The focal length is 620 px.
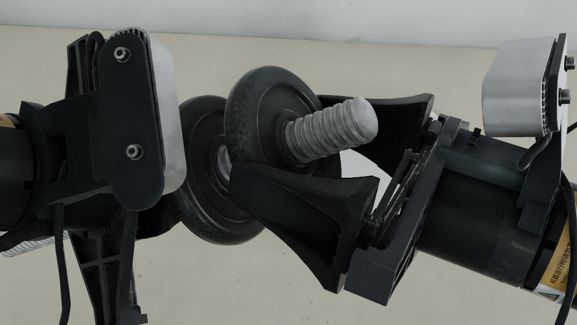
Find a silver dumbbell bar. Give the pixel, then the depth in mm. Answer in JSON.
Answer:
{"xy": [324, 132], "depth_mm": 317}

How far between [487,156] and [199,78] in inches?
23.69

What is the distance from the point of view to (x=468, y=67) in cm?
88.0

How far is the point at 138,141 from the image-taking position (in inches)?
10.52

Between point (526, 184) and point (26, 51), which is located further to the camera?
point (26, 51)

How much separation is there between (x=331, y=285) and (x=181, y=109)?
13.8 cm

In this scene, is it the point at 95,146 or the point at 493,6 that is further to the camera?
the point at 493,6

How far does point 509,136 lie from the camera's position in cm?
24.4

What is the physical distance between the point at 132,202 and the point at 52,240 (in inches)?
9.45

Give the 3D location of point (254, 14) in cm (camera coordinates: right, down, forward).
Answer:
(-4.7, -20.6, 86.4)

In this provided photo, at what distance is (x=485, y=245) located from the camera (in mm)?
286

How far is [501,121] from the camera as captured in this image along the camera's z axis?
0.24m

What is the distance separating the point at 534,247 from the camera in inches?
10.95

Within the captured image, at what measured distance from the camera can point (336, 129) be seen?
0.31 meters

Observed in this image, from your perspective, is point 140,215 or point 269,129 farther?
point 140,215

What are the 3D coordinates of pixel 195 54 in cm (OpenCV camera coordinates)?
(-13.1, -15.1, 86.8)

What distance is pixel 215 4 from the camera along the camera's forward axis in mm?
851

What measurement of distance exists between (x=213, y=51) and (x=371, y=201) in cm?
64.1
